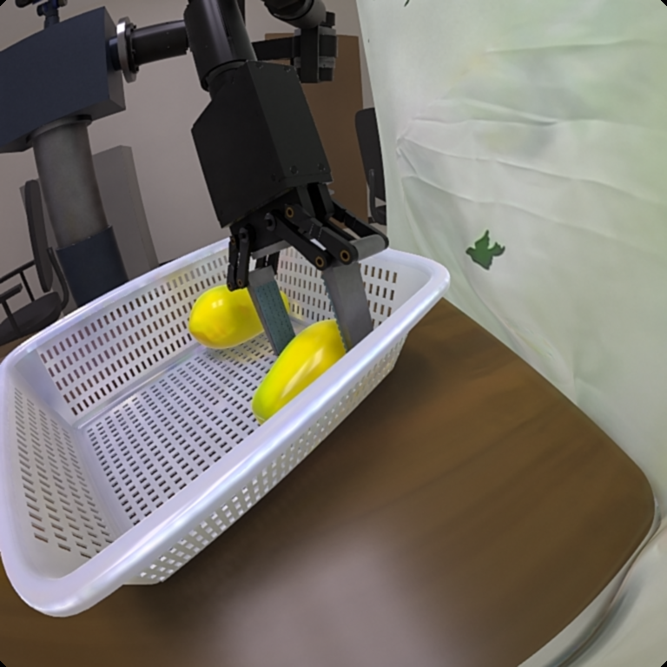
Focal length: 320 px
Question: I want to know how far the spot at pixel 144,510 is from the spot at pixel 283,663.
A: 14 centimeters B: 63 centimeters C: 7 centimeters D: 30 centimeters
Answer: A

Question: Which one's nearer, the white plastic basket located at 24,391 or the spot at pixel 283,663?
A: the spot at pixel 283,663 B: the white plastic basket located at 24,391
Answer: A

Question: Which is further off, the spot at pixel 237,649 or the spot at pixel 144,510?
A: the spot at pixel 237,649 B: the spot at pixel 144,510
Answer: B

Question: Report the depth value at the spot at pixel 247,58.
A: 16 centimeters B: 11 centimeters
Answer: A

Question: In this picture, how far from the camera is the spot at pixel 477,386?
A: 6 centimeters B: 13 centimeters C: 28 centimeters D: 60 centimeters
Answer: C

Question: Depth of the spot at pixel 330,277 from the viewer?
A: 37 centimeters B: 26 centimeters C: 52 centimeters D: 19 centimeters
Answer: D

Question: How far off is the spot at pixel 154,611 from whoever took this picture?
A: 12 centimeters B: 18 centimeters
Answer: A

